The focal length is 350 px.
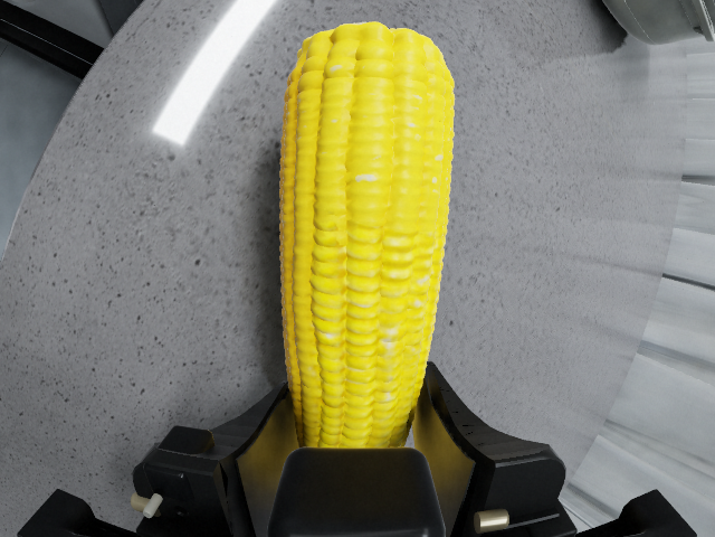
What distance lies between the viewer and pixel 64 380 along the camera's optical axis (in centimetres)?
11.5

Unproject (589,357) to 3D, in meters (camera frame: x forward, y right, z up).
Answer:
(0.311, 0.245, -0.094)

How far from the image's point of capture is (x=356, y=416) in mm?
94

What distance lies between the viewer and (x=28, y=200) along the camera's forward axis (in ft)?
0.321

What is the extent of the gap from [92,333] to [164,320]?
0.035 meters

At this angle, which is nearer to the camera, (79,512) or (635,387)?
(79,512)

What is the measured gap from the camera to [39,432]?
0.360ft

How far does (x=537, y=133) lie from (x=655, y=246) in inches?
13.03

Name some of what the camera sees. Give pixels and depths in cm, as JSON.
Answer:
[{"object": "yellow corn", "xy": [389, 213], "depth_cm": 8.1}]

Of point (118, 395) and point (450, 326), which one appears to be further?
point (450, 326)

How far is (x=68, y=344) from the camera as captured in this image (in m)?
0.115

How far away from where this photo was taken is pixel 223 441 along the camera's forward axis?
0.226 ft

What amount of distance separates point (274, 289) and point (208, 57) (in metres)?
0.106

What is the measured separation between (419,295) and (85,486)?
0.196 m

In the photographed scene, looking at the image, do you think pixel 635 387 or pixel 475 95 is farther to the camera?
pixel 635 387

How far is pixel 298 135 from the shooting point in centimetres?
8.2

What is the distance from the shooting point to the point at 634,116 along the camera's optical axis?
0.949 feet

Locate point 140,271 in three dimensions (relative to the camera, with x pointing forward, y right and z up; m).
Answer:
(0.126, -0.089, -0.001)
